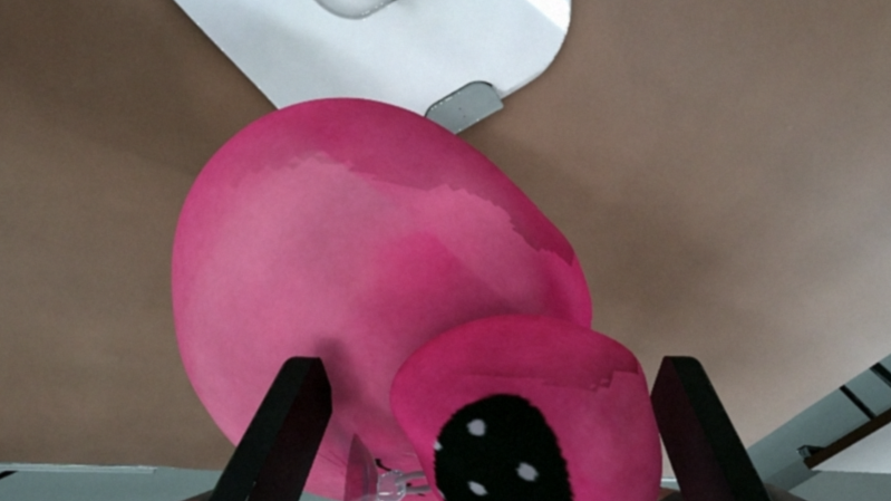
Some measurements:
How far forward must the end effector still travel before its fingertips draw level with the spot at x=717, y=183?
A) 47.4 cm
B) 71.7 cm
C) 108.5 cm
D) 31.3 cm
D
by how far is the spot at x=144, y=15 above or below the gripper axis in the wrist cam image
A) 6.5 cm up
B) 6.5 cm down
A
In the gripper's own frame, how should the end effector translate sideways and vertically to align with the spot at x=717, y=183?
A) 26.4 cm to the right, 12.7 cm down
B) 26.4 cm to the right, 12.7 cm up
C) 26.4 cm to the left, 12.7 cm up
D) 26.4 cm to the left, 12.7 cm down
A
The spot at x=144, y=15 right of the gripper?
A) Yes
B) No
B
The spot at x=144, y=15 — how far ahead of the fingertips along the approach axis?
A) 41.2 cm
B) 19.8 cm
B
